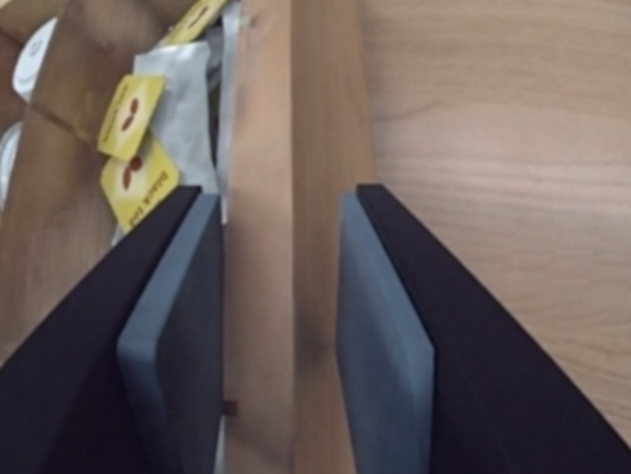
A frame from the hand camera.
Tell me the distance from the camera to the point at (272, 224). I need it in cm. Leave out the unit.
6.6
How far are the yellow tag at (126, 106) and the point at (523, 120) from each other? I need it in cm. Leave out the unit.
12.6
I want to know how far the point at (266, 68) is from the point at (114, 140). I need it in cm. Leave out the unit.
6.5
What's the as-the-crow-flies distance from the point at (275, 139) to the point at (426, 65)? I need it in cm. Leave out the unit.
10.4
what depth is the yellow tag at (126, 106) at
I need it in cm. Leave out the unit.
11.6
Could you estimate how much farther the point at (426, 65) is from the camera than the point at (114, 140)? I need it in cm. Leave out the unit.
3.3
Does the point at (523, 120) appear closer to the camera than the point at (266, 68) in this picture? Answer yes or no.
no
